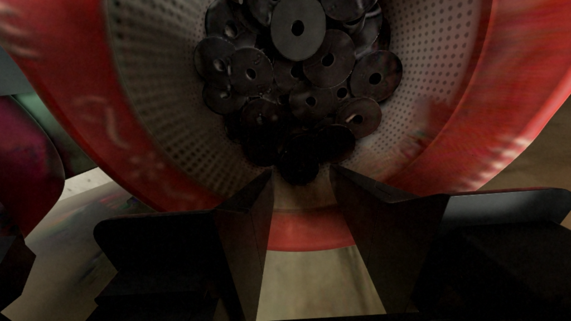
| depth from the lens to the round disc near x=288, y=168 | 13.1 centimeters. |
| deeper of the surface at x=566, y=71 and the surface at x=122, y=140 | The surface at x=122, y=140. |
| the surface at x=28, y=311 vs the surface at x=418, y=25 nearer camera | The surface at x=418, y=25. |
